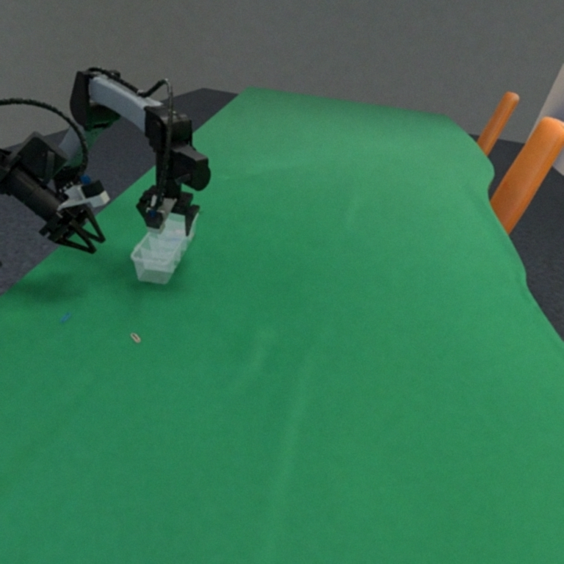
Query: What depth would a depth sensor at the camera report for the spot at (34, 196)? I need it in m.
Result: Approx. 0.735 m.
Query: How far away from the viewer does the spot at (509, 186) sit? I need it in m.
Result: Approx. 1.888 m.
Query: The spot at (134, 89) vs the spot at (540, 167), which is nearer the lens?
Result: The spot at (134, 89).
Query: distance from camera to the spot at (46, 217)? I need it in m.
Result: Approx. 0.756 m.
Query: The spot at (532, 149) is further than the spot at (2, 153) by how much? I need it in m.
Result: Approx. 1.036 m.
